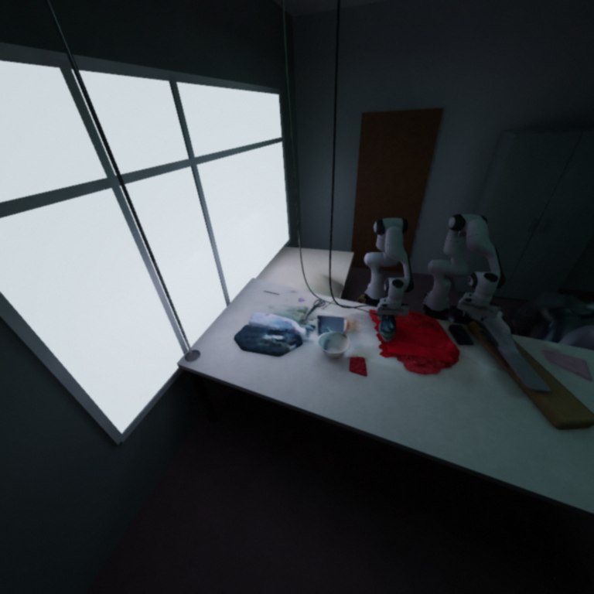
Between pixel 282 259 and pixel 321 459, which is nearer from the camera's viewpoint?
pixel 321 459

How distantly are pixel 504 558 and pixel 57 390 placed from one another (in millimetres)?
2411

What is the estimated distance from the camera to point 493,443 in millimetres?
1200

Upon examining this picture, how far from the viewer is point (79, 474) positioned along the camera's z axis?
1254mm

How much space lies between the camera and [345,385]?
1.494m

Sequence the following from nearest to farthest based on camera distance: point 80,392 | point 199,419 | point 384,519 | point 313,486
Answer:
1. point 80,392
2. point 384,519
3. point 313,486
4. point 199,419

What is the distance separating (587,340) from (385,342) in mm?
1912

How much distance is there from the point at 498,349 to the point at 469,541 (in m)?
1.105

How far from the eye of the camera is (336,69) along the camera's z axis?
3.152 ft

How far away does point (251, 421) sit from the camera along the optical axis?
2113 millimetres

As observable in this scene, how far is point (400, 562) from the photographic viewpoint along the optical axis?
141.5cm

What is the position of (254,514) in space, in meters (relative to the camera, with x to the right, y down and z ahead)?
(-0.269, 1.363, 1.617)

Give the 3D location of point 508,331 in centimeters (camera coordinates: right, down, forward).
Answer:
(134.3, 21.9, 164.1)

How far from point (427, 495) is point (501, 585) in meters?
0.447

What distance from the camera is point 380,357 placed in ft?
5.411

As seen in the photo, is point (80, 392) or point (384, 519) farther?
point (384, 519)

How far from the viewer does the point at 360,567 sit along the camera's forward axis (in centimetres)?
140.8
